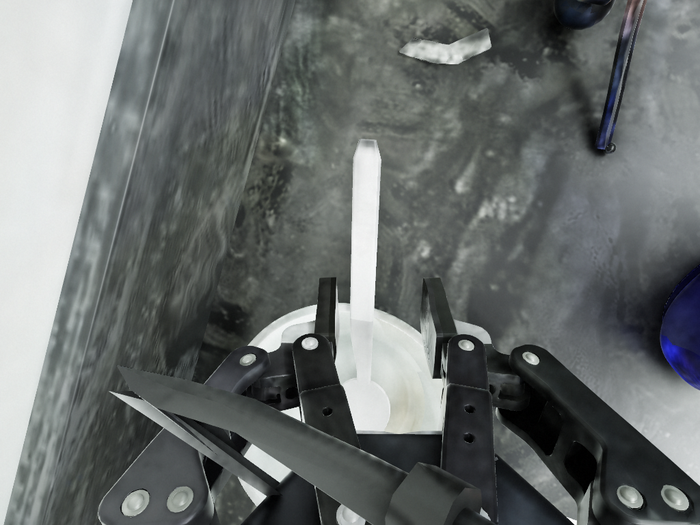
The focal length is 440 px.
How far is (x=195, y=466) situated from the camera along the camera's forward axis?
0.339 feet

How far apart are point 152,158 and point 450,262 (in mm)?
159

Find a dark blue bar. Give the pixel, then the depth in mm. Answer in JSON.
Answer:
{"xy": [605, 128], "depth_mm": 220}

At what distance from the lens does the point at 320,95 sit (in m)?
0.257

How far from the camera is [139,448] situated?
235 millimetres

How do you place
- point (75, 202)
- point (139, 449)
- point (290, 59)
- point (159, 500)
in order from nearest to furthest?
point (159, 500), point (75, 202), point (139, 449), point (290, 59)

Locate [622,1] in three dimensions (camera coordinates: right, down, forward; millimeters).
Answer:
(142, -136, 227)

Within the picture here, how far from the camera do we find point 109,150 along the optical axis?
6.57 inches

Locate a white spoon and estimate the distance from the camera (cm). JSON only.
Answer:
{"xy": [372, 399], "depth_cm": 23.8}

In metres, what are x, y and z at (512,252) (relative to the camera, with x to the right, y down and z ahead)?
(0.089, -0.005, 0.239)

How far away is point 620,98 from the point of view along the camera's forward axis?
0.696 ft

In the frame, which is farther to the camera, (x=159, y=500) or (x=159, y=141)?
(x=159, y=141)

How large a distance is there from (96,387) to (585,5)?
0.920 ft

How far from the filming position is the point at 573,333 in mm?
234

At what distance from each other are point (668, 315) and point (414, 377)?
0.421 feet

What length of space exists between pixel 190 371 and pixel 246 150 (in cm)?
13.9

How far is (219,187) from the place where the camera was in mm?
236

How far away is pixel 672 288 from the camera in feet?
0.740
